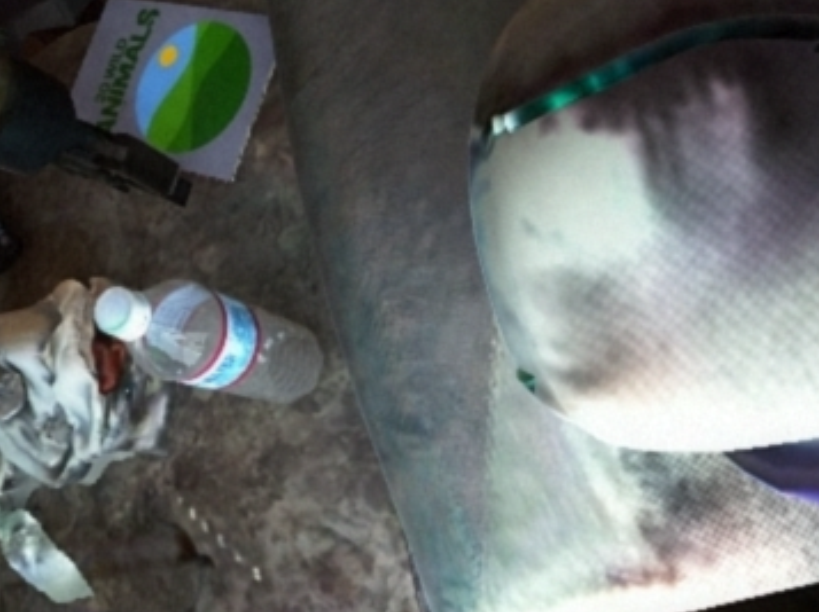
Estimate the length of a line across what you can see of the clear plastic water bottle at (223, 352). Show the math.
True size ≈ 6.1 cm
Edges: (209, 389), (243, 300)
Size in pixels = √((243 − 209)² + (389 − 300)²) = 95 px
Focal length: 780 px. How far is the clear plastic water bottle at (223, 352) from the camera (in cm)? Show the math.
Distance from the camera = focal length × true size / size in pixels = 780 × 6.1 / 95 = 50.1 cm
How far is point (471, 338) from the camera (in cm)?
40.2
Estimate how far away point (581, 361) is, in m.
0.23
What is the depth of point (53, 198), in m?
0.76
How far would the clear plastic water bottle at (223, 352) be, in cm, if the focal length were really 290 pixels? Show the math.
Distance from the camera = focal length × true size / size in pixels = 290 × 6.1 / 95 = 18.6 cm
